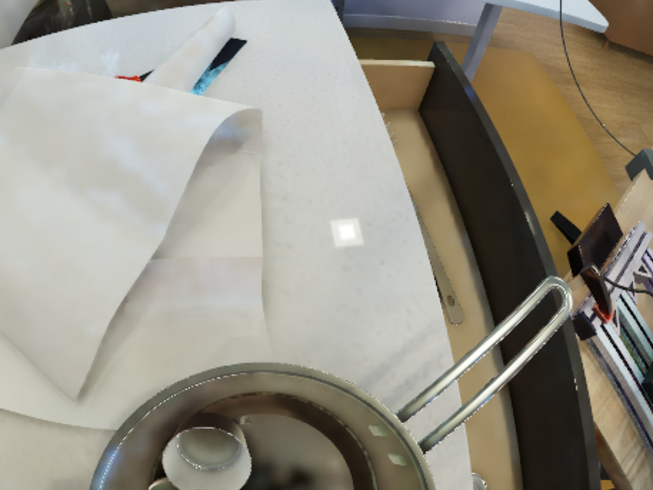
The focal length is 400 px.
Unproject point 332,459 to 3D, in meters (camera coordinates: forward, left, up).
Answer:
(0.258, -0.009, -0.151)

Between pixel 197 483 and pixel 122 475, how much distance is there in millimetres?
67

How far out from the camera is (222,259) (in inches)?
11.22

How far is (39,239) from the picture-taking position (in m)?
0.25

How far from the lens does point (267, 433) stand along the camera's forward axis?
26.0 cm

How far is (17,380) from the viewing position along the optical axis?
24.1 cm

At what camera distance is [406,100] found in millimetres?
641

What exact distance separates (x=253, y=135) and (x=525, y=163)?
5.505 feet

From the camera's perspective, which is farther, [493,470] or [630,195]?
[630,195]

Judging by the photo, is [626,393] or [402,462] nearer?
[402,462]

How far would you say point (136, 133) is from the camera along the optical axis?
10.70 inches

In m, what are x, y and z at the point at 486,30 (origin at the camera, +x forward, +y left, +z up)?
(1.516, -0.737, 0.925)

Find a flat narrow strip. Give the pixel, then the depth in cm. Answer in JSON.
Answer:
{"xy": [225, 55], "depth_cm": 42.7}

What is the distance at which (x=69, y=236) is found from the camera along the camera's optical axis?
10.19 inches

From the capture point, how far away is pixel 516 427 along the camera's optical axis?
454 millimetres

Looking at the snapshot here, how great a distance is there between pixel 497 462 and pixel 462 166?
40.4 cm

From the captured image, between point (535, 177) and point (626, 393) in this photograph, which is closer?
point (626, 393)

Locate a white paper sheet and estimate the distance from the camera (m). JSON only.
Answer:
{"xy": [129, 266], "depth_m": 0.252}

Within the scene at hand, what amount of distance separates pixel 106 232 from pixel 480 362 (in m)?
0.46
